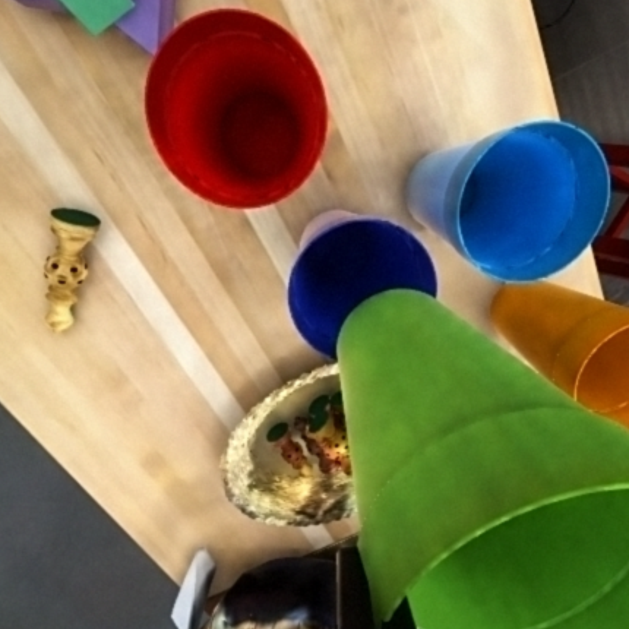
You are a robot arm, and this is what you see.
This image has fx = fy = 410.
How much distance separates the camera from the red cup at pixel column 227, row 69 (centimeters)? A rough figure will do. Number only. 26
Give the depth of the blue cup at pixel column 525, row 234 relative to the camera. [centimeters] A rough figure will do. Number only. 28
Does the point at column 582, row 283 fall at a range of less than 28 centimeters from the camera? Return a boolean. false
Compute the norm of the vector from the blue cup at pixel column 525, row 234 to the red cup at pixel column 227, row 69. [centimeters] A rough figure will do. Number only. 23
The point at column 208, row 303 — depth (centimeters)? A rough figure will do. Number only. 39
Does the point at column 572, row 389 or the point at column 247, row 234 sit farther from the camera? point at column 247, row 234
